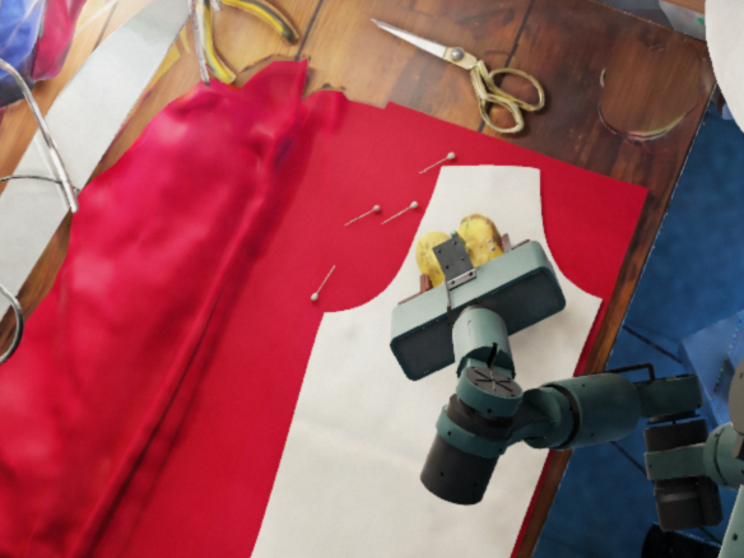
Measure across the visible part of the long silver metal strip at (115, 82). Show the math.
Actual size ≈ 6.6 cm
Endpoints: (82, 62), (139, 98)
Size in pixels = √((139 − 82)² + (98 − 62)²) = 67 px
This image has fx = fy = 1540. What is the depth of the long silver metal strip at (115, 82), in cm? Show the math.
Depth = focal length × actual size ÷ size in pixels = 1540 × 6.6 ÷ 67 = 151.7 cm
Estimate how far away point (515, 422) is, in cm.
123.9
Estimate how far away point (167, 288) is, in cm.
151.6
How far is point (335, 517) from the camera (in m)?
1.495
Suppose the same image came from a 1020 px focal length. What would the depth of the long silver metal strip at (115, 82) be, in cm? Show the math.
Depth = focal length × actual size ÷ size in pixels = 1020 × 6.6 ÷ 67 = 100.5 cm
